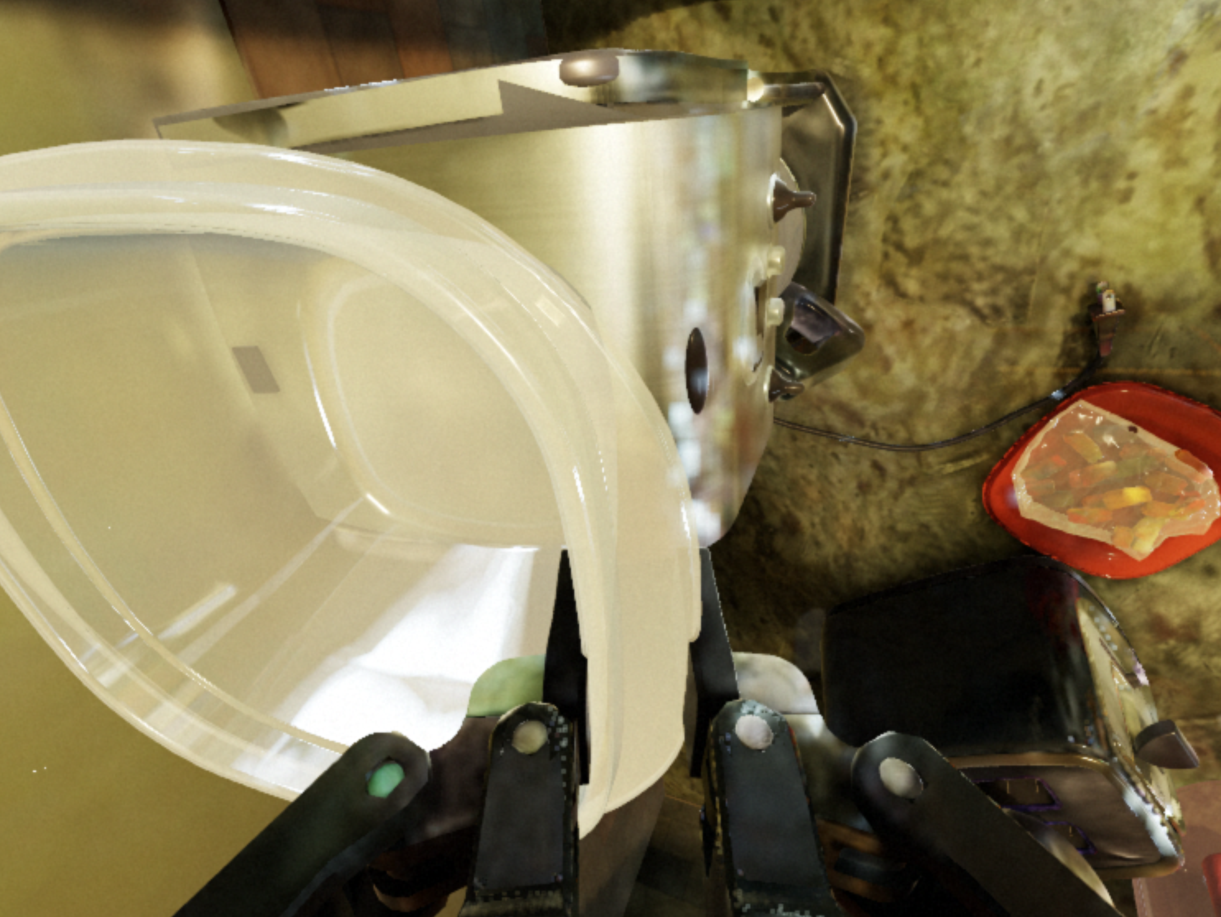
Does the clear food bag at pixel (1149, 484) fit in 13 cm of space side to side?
yes
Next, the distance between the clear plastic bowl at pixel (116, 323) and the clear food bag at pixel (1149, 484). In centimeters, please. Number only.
60.2
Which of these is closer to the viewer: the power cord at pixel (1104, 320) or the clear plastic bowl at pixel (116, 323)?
clear plastic bowl
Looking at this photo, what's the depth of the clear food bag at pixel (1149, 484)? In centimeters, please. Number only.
43.7
